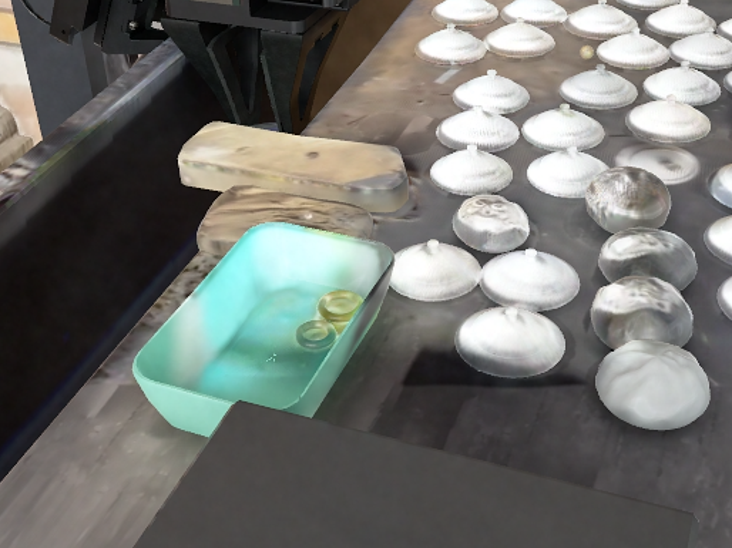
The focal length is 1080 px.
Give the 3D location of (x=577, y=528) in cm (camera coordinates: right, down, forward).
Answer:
(4.0, 4.8, 20.7)

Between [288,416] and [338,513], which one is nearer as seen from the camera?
[338,513]

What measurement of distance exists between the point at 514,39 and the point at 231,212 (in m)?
0.17

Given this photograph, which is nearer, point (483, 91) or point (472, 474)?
point (472, 474)

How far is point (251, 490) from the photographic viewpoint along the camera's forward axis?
0.711 ft

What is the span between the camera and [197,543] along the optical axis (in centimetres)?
20.6

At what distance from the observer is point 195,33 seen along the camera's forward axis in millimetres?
504

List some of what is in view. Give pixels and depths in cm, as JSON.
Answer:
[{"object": "shiny rounded ornament", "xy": [635, 197], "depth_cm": 33.6}, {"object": "green plastic container", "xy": [212, 339], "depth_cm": 30.1}, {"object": "light wooden block", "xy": [385, 170], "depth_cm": 36.5}]

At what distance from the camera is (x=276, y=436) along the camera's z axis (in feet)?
0.75

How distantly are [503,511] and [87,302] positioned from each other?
314mm

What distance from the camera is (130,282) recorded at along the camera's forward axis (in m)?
0.52

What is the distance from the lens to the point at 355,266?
0.32m

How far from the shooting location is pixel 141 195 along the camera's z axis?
1.674ft

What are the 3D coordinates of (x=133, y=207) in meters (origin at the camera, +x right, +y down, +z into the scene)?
(-0.109, -0.031, 0.505)

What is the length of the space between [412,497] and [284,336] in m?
0.10

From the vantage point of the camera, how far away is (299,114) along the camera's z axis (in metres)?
0.55

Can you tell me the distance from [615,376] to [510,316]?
3.4 centimetres

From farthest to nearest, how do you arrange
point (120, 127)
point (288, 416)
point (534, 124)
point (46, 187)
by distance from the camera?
point (120, 127) > point (46, 187) > point (534, 124) > point (288, 416)
